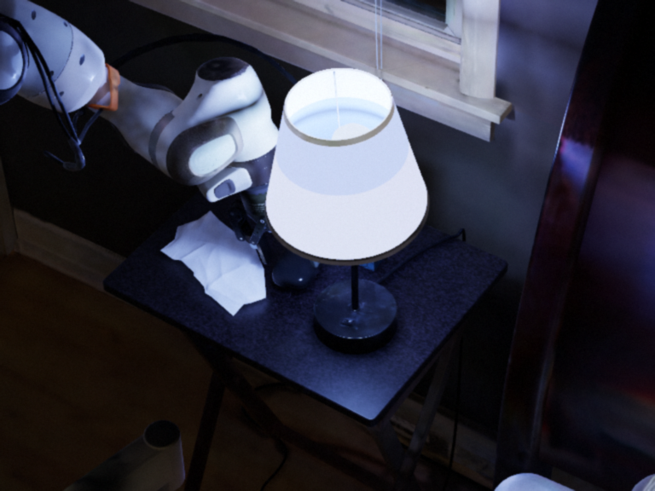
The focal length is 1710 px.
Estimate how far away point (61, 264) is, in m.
3.447
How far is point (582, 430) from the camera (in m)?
2.354
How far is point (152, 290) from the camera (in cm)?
250.5
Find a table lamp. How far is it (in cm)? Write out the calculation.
Location: (367, 214)
Edge pixels: (275, 237), (424, 182)
Span in the image = √((424 − 275)² + (237 − 182)²) = 159 px
True span ≈ 20.7 cm
Distance from the camera = focal length × true span / span in the image = 1710 × 20.7 / 159 = 222.6 cm
